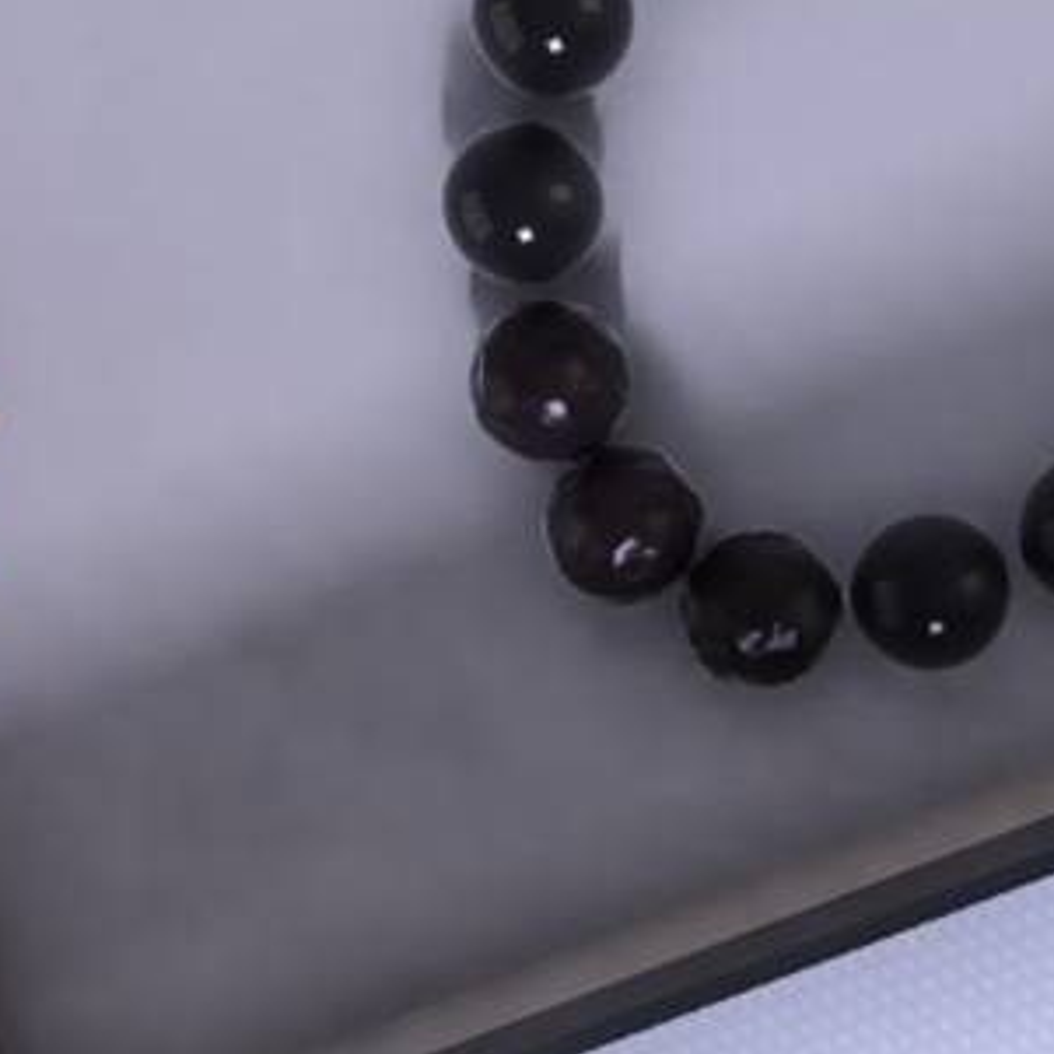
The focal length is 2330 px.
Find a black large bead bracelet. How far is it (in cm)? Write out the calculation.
Pixel: (775, 576)
Endpoints: (479, 337), (798, 681)
Apparent span = √((798 − 479)² + (681 − 337)²) = 469 px
Real span ≈ 4.2 cm
Distance from the camera = focal length × real span ÷ apparent span = 2330 × 4.2 ÷ 469 = 20.9 cm
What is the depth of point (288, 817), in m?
0.228
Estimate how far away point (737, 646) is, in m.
0.209
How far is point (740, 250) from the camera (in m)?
0.219
